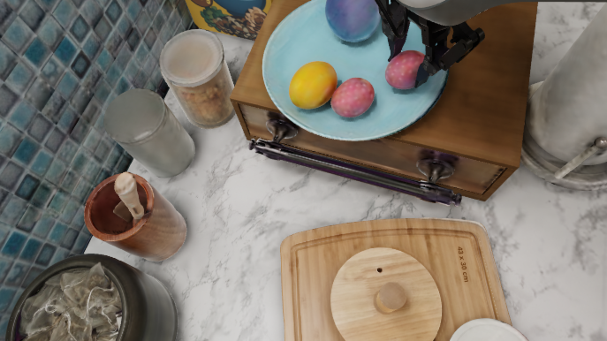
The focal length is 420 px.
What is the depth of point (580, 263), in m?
0.591
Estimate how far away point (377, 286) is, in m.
0.561
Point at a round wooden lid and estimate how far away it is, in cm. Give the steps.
Location: (383, 312)
Opposite edges: (330, 294), (438, 294)
Span in pixels = 438 - 330 = 108 px
Physical span: about 14.1 cm
Depth = focal length * physical span / span in pixels = 420 * 14.1 / 108 = 54.8 cm
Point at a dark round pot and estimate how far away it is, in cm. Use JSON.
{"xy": [159, 315], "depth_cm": 53.8}
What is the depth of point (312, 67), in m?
0.550
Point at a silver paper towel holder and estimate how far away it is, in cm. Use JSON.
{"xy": [543, 169], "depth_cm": 64.1}
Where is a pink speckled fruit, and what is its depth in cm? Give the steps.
Location: (400, 79)
Opposite edges: (397, 88), (409, 50)
Span in pixels = sqrt((409 - 397)^2 + (88 - 50)^2) = 40 px
Physical span: about 5.3 cm
Depth = focal length * physical span / span in pixels = 420 * 5.3 / 40 = 55.6 cm
